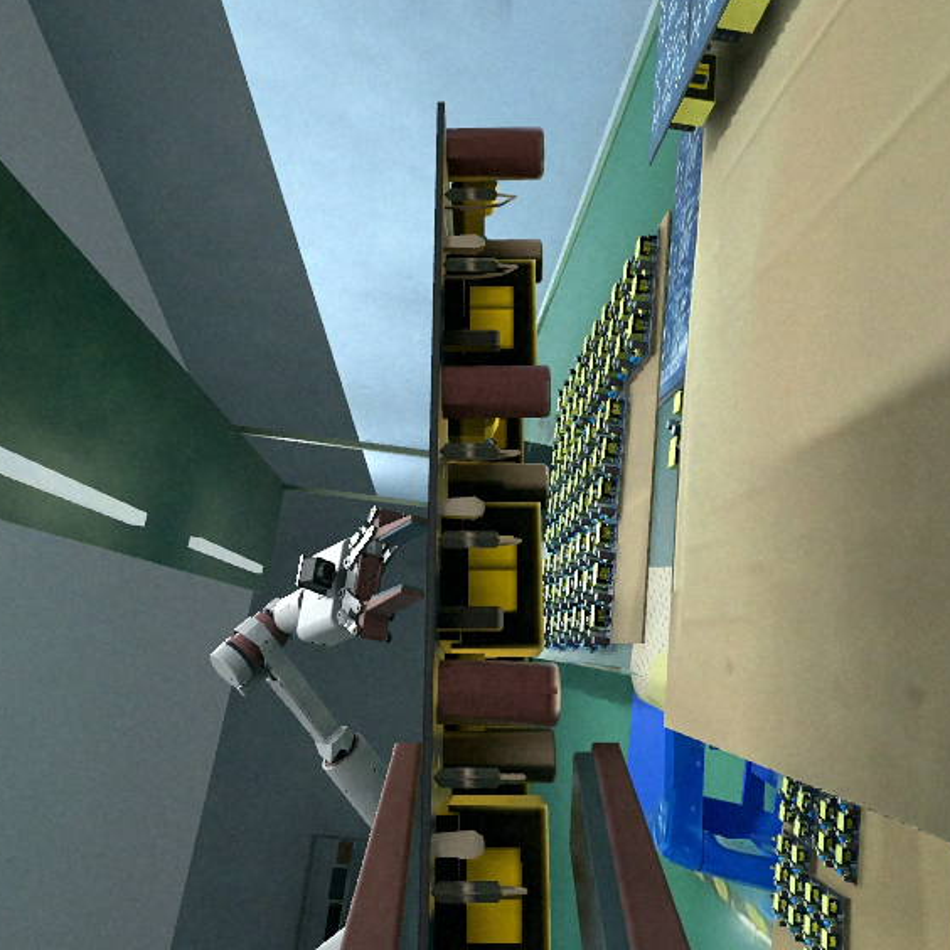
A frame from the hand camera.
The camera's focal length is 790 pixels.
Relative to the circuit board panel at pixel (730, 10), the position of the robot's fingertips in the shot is lower.
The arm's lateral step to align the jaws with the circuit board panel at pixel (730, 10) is 77 mm right.
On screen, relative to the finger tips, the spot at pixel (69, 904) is lower.
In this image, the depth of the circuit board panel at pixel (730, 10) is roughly 260 mm.
